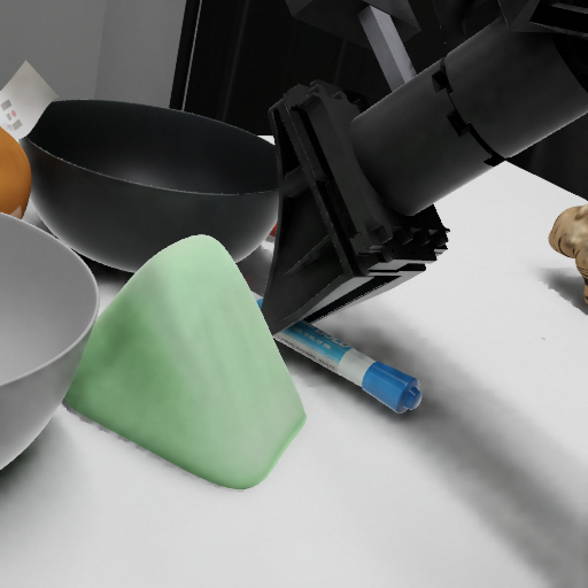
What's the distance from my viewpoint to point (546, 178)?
1218 mm
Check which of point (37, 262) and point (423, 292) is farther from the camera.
Point (423, 292)
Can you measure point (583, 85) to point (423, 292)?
243 mm
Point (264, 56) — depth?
1773 mm
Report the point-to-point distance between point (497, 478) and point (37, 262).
231 mm
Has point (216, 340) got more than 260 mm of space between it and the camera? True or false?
True
